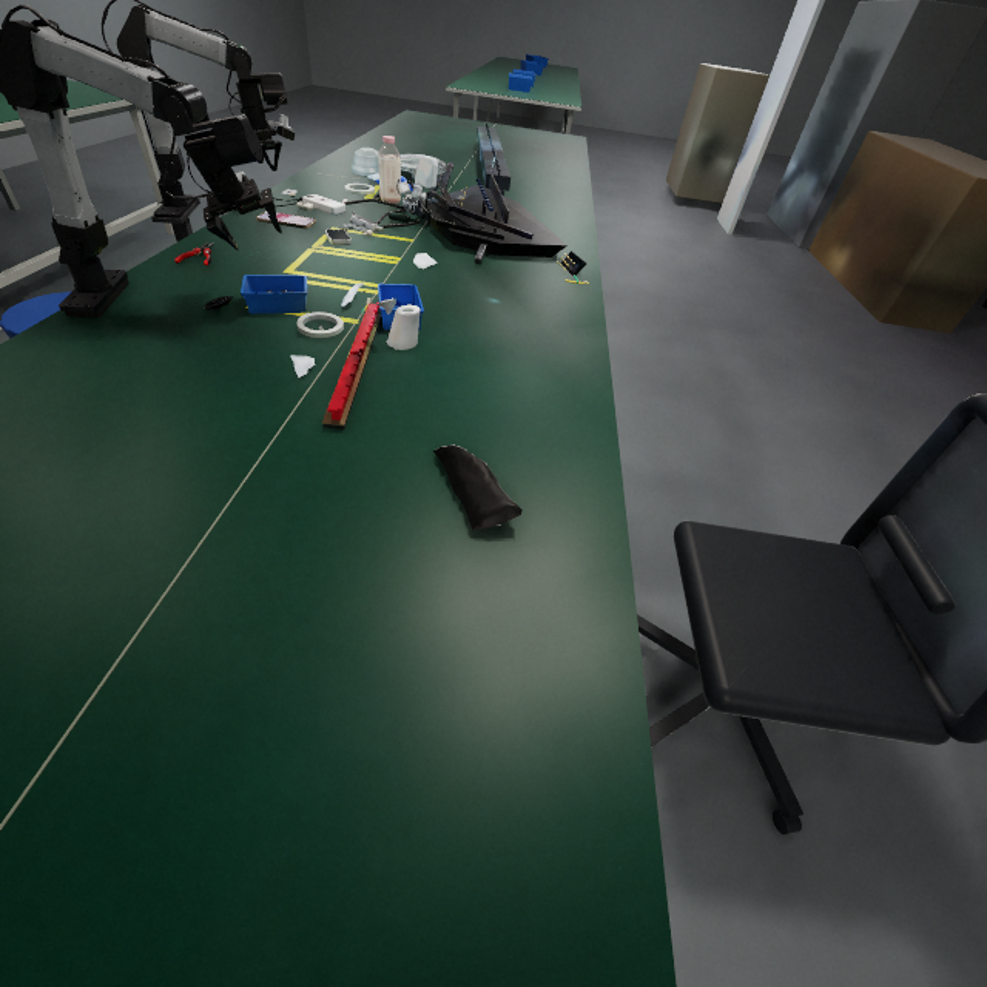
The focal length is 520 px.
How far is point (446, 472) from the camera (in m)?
0.869
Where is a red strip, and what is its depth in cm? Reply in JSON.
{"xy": [357, 367], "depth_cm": 101.4}
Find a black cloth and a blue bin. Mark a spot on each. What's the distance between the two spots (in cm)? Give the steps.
Black cloth: at (466, 475), depth ≈ 82.1 cm
Blue bin: at (253, 289), depth ≈ 124.2 cm
Difference in the image plane ≈ 70.7 cm
Depth difference = 124.2 − 82.1 = 42.1 cm
Distance = √(difference in the image plane² + depth difference²) = √(70.7² + 42.1²) = 82.3 cm
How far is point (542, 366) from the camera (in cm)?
116.3
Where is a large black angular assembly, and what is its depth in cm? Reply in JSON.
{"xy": [466, 221], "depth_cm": 164.1}
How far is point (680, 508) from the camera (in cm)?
196.1
